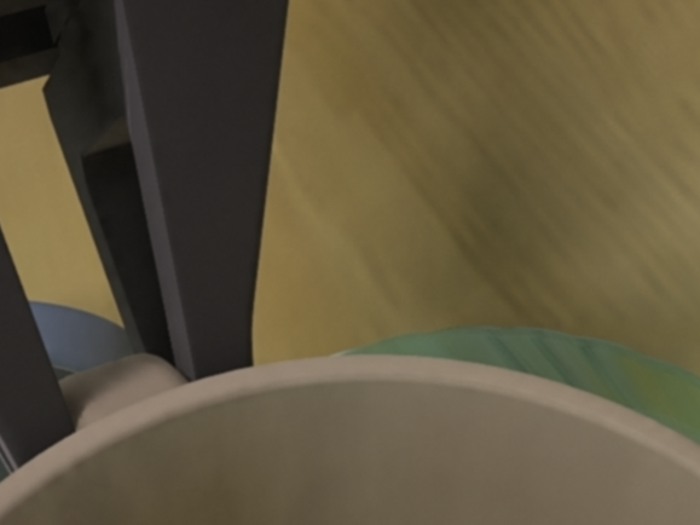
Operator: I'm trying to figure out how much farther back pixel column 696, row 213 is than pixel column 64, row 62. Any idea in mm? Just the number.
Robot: 132
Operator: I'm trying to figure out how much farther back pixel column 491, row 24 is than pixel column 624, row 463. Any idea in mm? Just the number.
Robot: 251
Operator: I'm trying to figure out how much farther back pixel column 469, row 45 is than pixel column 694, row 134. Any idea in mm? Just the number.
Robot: 56
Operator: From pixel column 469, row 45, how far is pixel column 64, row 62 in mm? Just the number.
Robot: 215
